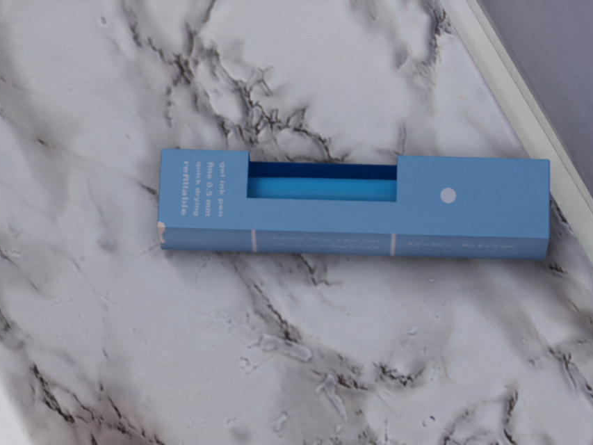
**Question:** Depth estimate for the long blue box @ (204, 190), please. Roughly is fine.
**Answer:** About 46 inches

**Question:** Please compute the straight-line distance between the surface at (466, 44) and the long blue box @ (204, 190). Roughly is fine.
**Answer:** About 6 inches

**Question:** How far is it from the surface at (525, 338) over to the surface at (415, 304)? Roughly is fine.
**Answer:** About 2 inches

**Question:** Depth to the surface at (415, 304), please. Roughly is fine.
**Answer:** About 46 inches

